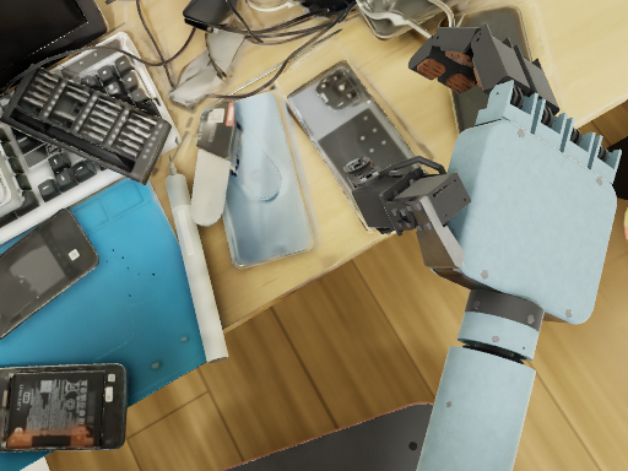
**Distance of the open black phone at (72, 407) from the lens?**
600 mm

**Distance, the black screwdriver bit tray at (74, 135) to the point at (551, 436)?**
1010 mm

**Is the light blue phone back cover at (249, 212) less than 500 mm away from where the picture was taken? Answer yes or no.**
No

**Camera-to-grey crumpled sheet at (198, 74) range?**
667 mm

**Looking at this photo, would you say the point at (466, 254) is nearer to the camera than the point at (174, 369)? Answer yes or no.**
Yes

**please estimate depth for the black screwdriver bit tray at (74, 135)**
647 mm

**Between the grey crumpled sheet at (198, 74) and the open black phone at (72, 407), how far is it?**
335 mm

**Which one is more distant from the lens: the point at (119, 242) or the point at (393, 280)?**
The point at (393, 280)

